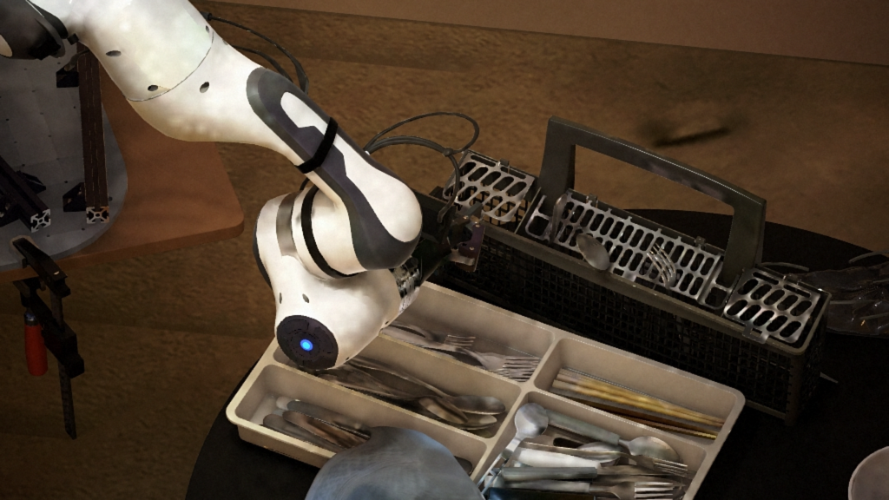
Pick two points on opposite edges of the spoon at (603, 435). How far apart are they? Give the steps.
Actual span ≈ 15.0 cm
Edges: (547, 420), (678, 455)
Span in pixels = √((678 − 547)² + (455 − 420)²) = 136 px
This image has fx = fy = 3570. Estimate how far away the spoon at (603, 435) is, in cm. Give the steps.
Distance = focal length × actual span / span in pixels = 3570 × 15.0 / 136 = 393.8 cm
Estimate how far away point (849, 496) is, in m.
3.758
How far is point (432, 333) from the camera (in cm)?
400.7
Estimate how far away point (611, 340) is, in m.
3.997
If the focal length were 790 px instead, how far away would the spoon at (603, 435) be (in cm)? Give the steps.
Distance = focal length × actual span / span in pixels = 790 × 15.0 / 136 = 87.1 cm
